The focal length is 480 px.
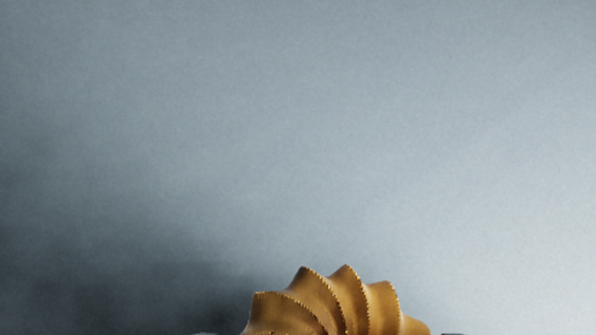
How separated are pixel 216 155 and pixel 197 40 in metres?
0.039

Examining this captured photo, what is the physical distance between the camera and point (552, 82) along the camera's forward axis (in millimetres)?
147

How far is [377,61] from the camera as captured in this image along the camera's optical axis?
5.89 inches

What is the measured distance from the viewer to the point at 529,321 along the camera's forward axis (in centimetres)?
12.5

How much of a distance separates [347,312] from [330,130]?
6.6 cm

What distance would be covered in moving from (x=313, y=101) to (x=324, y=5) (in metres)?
0.035

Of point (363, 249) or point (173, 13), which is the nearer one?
point (363, 249)

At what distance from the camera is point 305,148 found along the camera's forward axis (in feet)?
0.461

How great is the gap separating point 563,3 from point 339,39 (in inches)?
3.05

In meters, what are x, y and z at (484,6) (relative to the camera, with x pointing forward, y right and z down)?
(0.156, 0.062, -0.054)

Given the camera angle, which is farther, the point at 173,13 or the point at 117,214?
the point at 173,13

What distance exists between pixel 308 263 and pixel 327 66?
0.201ft

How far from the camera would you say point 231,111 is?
0.144m

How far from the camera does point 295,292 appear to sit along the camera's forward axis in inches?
3.70

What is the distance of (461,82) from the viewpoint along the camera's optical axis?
14.7 cm

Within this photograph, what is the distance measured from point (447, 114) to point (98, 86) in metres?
0.106

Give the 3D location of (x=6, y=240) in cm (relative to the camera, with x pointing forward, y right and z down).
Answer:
(13.2, -7.9, 2.0)

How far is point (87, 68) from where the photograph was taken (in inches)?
5.86

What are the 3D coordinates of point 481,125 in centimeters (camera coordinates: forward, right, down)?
(14.3, 5.6, -1.3)

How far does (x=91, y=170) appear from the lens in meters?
0.138
